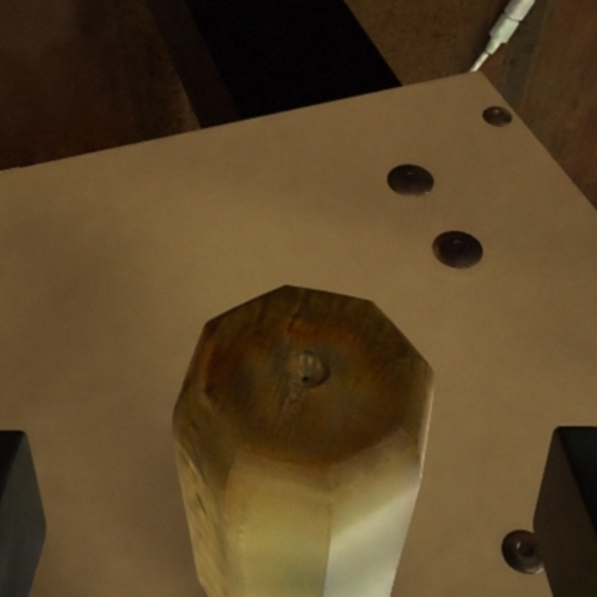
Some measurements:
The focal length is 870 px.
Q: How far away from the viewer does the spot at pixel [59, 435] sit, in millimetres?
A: ~306 mm
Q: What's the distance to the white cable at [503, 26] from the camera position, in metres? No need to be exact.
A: ~1.15 m
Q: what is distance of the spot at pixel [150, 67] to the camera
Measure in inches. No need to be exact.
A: ~41 in
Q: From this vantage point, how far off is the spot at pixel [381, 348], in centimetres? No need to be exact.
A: ~12 cm
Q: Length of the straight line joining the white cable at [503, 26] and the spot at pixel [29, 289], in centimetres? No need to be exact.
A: ~96 cm
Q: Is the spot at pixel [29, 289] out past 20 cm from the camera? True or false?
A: True
